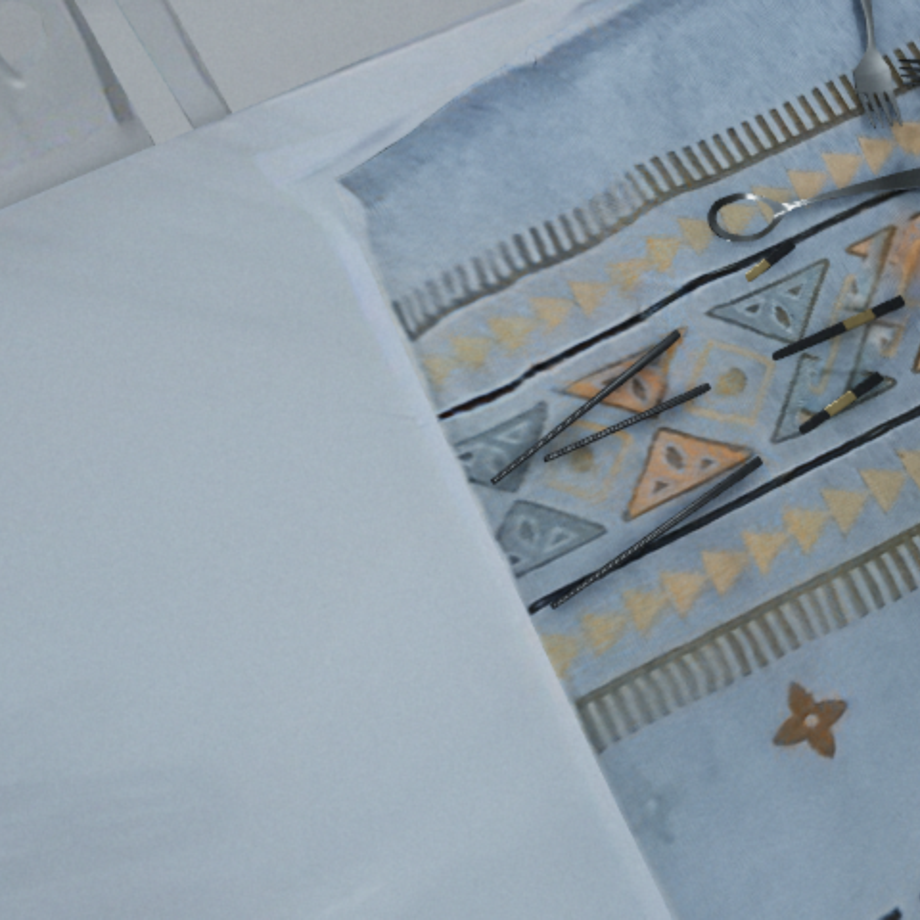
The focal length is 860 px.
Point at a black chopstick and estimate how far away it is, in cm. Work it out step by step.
Location: (608, 566)
Opposite edges: (552, 608), (760, 459)
Size in pixels = sqrt((760 - 552)^2 + (608 - 459)^2) = 256 px
Real size: about 15.1 cm
Distance from the camera = focal length * real size / size in pixels = 860 * 15.1 / 256 = 50.7 cm
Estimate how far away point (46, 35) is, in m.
0.593
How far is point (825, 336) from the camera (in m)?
0.525
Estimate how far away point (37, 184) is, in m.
0.659
